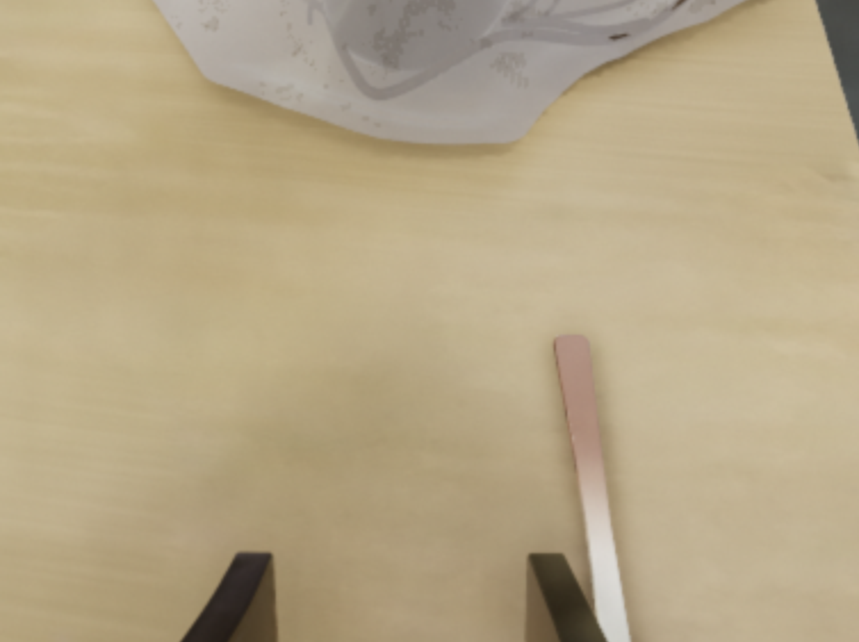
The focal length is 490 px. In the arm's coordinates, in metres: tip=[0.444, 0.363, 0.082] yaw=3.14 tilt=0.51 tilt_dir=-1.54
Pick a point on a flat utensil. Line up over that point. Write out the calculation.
Flat utensil: at (586, 442)
Going straight down, the gripper lands at: (408, 576)
Offset right in the picture ≈ 0.055 m
Offset up in the picture ≈ 0.037 m
Picture right, in the arm's axes = (cos(yaw), sin(yaw)) = (cos(3.14), sin(3.14)) = (-1.000, 0.002)
Picture up, in the arm's axes = (-sin(yaw), cos(yaw)) = (-0.002, -1.000)
Move = offset right × picture right + offset up × picture up = 0.055 × (-1.000, 0.002) + 0.037 × (-0.002, -1.000) = (-0.055, -0.037) m
Target = tip + move = (0.444, 0.363) + (-0.055, -0.037) = (0.389, 0.326) m
Distance to move = √((-0.055)² + (-0.037)²) = 0.066 m
Lined up before moving (within 0.02 m)? 0.066 ≥ 0.02, so no
